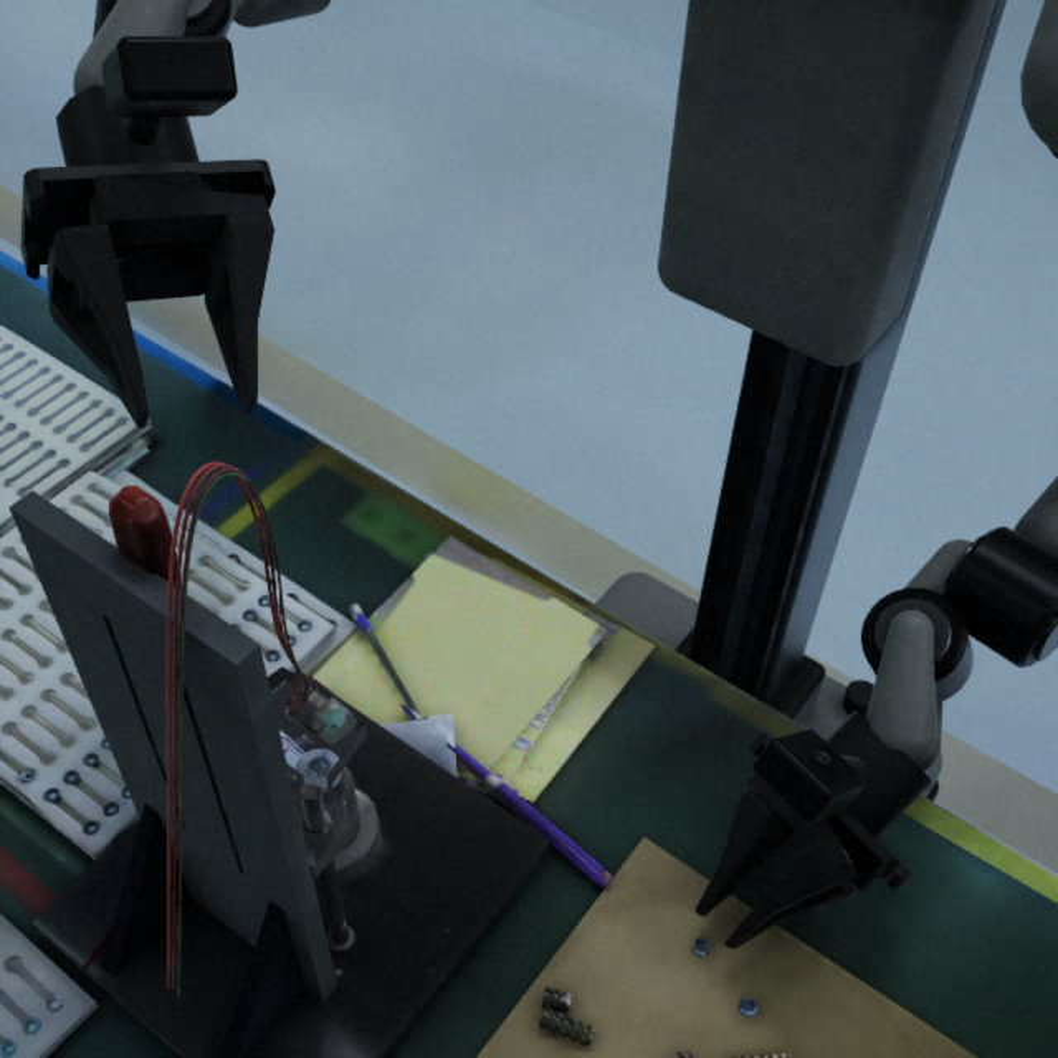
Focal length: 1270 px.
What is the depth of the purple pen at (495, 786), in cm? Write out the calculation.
Physical size ≈ 15.1 cm
Opposite edges: (429, 729), (609, 884)
Size in pixels = √((609 − 429)² + (884 − 729)²) = 238 px
Depth = focal length × physical size / size in pixels = 1270 × 15.1 / 238 = 80.6 cm
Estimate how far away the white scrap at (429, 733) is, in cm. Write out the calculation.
Physical size ≈ 2.8 cm
Opposite edges: (418, 751), (443, 714)
Size in pixels = √((443 − 418)² + (751 − 714)²) = 45 px
Depth = focal length × physical size / size in pixels = 1270 × 2.8 / 45 = 79.0 cm
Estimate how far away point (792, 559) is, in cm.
121.2
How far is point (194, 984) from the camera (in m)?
0.701
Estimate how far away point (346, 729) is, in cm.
64.6
